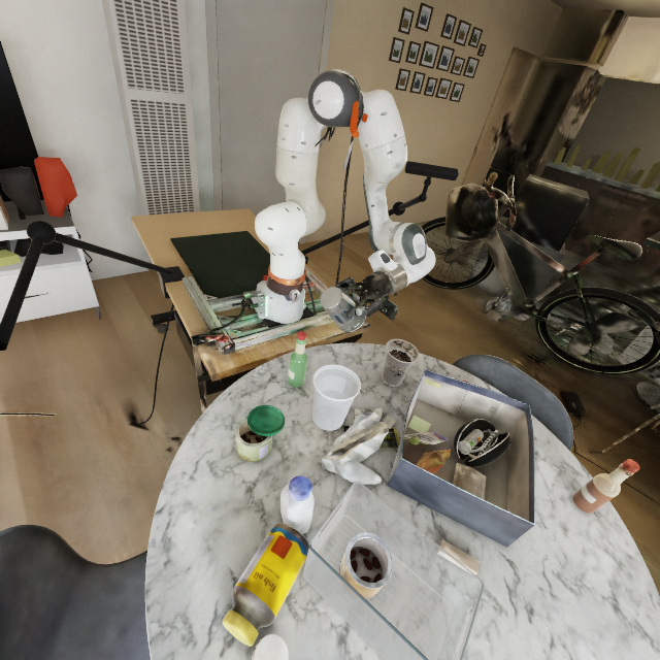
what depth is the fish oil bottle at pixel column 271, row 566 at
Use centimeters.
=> 55.0
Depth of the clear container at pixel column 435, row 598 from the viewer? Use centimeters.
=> 61.7
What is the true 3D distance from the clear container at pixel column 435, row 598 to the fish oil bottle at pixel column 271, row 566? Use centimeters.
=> 31.1
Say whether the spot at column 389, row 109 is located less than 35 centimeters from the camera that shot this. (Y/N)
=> N
